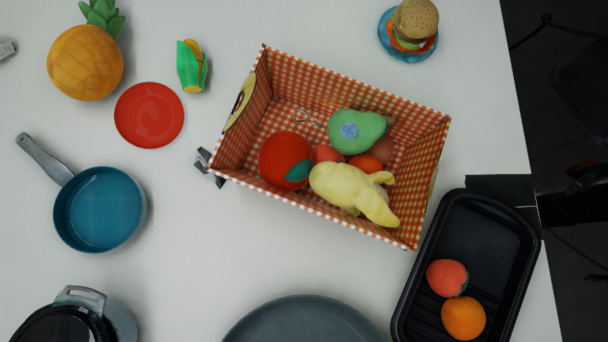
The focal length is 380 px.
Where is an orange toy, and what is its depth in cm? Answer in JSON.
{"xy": [464, 317], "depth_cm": 48.1}
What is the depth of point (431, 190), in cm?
42.9
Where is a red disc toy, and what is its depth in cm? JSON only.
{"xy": [150, 115], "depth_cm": 54.6}
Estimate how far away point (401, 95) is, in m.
0.59
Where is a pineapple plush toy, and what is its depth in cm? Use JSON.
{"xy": [90, 48], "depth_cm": 48.7}
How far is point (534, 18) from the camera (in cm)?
153.9
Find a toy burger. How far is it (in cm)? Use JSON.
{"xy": [414, 32], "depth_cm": 55.0}
